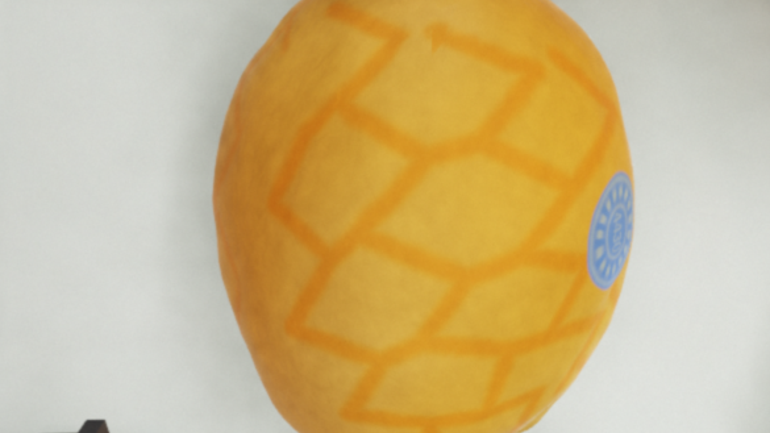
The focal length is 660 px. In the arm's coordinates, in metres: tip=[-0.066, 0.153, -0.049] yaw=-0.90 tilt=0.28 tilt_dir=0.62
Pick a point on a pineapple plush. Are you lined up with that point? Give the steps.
Pineapple plush: at (433, 295)
Where the gripper would land: (486, 357)
Offset right in the picture ≈ -0.009 m
Offset up in the picture ≈ 0.011 m
Picture right, in the arm's axes = (cos(yaw), sin(yaw)) = (cos(-0.90), sin(-0.90)) = (0.622, -0.783)
Picture up, in the arm's axes = (-sin(yaw), cos(yaw)) = (0.783, 0.622)
Move = offset right × picture right + offset up × picture up = -0.009 × (0.622, -0.783) + 0.011 × (0.783, 0.622) = (0.003, 0.014) m
Goal = tip + move = (-0.066, 0.153) + (0.003, 0.014) = (-0.063, 0.167) m
Distance to move = √(0.003² + 0.014²) = 0.014 m
Lined up (within 0.02 m)? 0.014 < 0.02, so yes
